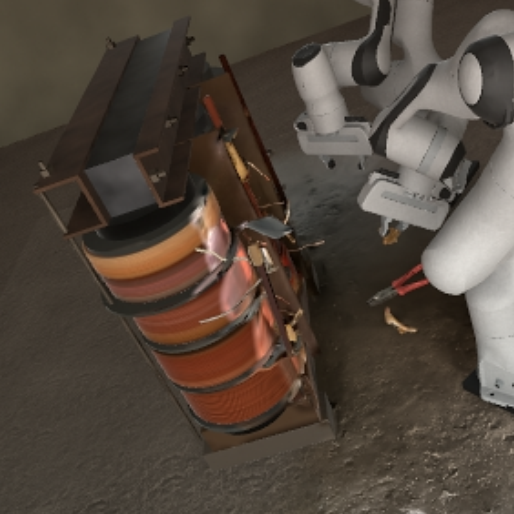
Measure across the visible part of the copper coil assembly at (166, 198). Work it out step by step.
True span ~ 81.7 cm
Opposite edges: (98, 64), (286, 431)
Span in the image = sqrt((286 - 98)**2 + (431 - 64)**2) = 412 px
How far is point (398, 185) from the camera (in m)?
1.43
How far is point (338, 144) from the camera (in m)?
1.60
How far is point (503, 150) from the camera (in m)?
0.98
